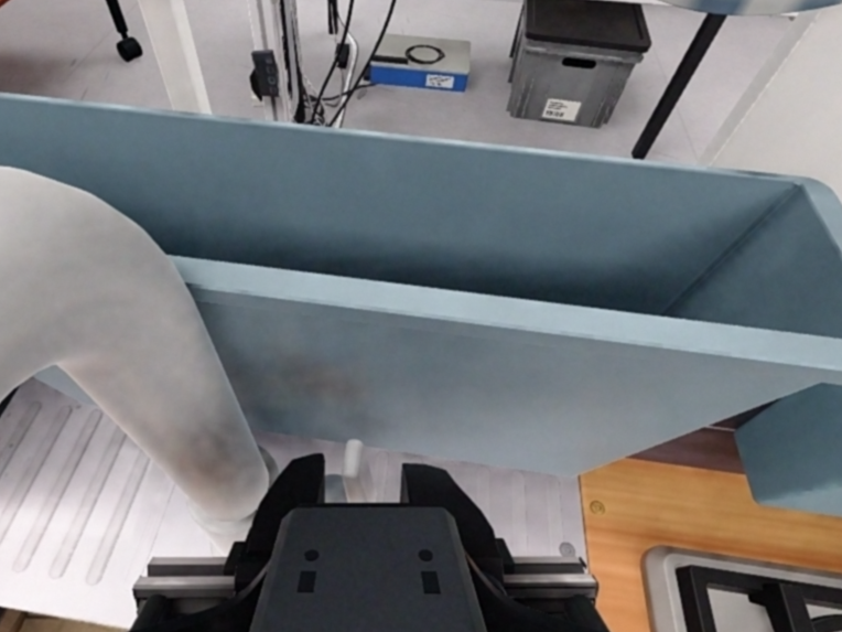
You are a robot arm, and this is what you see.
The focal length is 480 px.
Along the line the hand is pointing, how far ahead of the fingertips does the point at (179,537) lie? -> 7.0 centimetres
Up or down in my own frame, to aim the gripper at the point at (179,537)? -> down
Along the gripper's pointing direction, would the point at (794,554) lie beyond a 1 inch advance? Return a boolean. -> true
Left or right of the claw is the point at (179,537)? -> left
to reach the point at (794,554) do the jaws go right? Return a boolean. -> true
